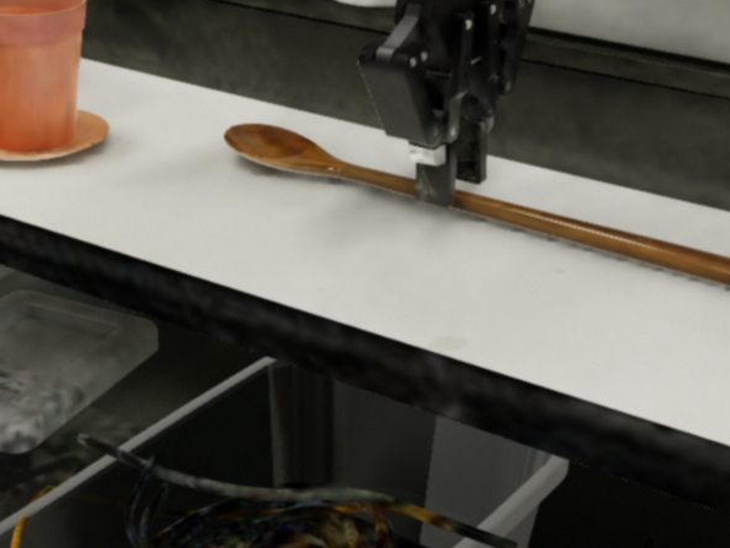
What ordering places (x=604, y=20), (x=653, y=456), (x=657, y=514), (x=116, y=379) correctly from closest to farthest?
(x=653, y=456) < (x=604, y=20) < (x=116, y=379) < (x=657, y=514)

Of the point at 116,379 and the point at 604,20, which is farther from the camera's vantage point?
the point at 116,379

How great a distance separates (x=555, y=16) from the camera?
2.423 feet

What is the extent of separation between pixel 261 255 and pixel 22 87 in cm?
19.9

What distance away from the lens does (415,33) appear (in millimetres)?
624

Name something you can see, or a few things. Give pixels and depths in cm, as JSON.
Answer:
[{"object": "tangled cables", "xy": [300, 510], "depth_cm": 89.9}, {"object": "orange saucer", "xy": [87, 128], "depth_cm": 79.3}, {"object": "grey lid", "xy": [31, 367], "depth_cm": 96.7}]

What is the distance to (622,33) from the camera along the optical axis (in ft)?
2.360

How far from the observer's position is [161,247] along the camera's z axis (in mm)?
641

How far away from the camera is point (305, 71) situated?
2.782 feet

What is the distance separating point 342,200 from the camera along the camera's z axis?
0.711 m

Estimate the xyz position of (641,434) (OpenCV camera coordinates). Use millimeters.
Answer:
(110, 64, 509)

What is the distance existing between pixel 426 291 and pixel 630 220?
154mm

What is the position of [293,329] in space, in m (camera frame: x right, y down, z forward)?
(-0.033, 0.025, 0.588)

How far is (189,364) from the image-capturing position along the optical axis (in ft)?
3.482

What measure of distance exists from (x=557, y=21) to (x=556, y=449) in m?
0.302

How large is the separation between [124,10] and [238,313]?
397 mm

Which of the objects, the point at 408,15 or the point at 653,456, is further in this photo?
the point at 408,15

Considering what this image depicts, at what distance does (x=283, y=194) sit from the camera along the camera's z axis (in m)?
0.716
